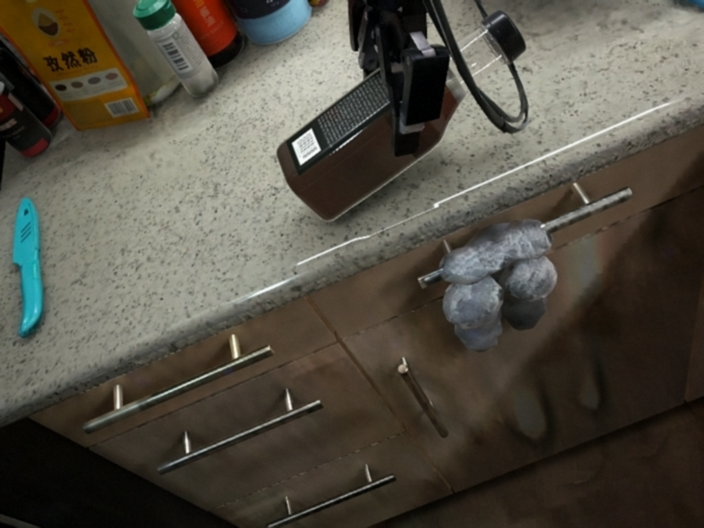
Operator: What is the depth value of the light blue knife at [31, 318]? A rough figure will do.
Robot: About 0.63 m.
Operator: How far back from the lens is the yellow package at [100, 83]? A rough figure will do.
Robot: About 0.74 m.
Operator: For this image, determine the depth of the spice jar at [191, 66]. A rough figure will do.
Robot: About 0.73 m.
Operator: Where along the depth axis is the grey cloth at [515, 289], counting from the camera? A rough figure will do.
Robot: About 0.63 m.
